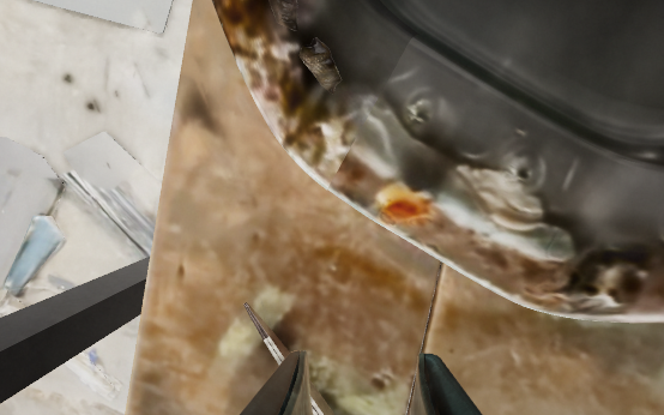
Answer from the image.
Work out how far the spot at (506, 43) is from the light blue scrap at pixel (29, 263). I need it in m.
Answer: 1.279 metres
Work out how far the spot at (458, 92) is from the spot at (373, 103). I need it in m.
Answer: 0.030 metres
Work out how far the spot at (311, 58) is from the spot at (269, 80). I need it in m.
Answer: 0.018 metres
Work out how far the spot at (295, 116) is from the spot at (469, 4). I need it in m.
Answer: 0.080 metres
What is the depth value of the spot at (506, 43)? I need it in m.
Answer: 0.177 metres
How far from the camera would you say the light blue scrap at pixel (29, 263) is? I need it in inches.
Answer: 45.9 inches
